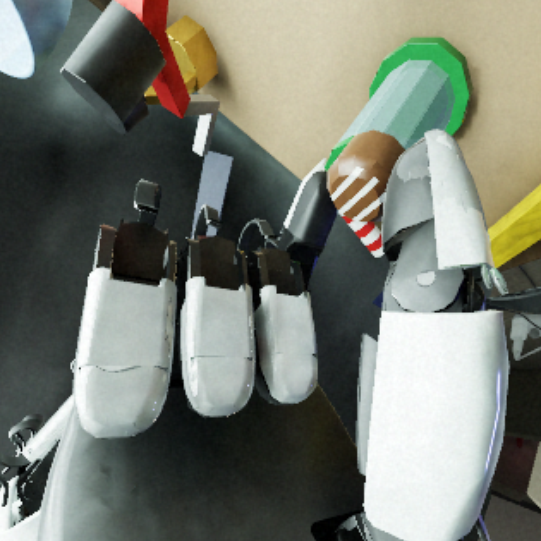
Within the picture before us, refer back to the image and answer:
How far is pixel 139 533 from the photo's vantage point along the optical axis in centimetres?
5.3

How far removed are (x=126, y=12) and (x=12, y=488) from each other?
0.748 feet

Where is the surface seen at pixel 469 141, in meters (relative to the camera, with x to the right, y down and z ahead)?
(0.110, -0.065, 0.162)

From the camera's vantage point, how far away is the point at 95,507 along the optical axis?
0.188 ft

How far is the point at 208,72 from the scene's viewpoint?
0.228 meters

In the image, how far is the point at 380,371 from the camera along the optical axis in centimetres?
5.9

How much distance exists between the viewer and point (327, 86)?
0.194 m

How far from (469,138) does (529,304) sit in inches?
5.47

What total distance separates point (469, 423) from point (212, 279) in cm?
6.8

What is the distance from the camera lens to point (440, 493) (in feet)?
0.140

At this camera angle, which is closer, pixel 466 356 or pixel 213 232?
pixel 466 356

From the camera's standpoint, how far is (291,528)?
2.35 inches

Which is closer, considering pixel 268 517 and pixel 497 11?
pixel 268 517

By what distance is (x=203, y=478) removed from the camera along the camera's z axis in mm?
67

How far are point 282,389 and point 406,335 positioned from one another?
0.032 metres

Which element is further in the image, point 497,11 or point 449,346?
point 497,11

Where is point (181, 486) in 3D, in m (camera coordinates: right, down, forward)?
(-0.021, 0.054, 0.064)

